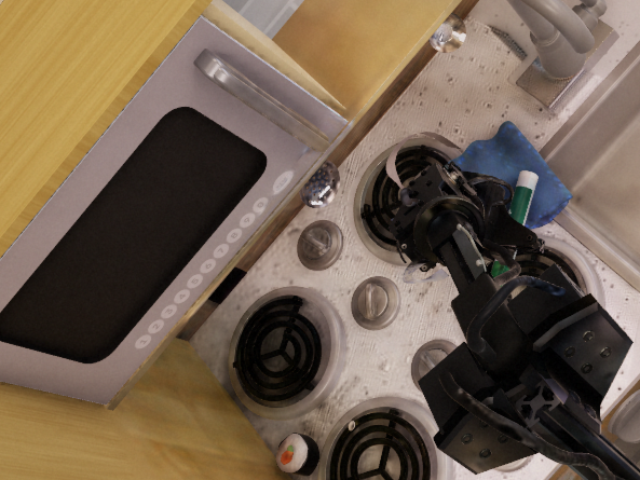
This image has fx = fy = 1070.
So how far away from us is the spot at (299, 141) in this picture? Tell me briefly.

That's 82.6 cm.

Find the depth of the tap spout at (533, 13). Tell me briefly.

I'd estimate 92.5 cm.

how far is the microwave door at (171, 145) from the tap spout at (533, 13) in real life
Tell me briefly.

It comes to 36.3 cm.

